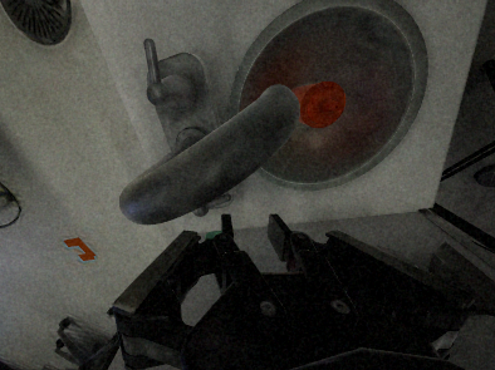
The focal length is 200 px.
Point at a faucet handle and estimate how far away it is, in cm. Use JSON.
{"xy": [161, 95], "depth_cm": 14.3}
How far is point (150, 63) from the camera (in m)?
0.137
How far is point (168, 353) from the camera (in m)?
0.069
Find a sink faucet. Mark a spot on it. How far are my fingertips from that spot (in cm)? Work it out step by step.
Where the fingertips would meet: pixel (249, 224), depth: about 17.1 cm
Sink faucet: pixel (182, 174), depth: about 6.1 cm
Ahead = object depth - fingertip depth = 6.1 - 17.1 = -11.0 cm
Right of the fingertips: about -3.6 cm
Down from the fingertips: about -2.8 cm
Straight-line distance = sqrt(ahead^2 + right^2 + down^2) = sqrt((-11.0)^2 + (-3.6)^2 + (-2.8)^2) = 11.9 cm
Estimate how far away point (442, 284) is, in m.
0.081
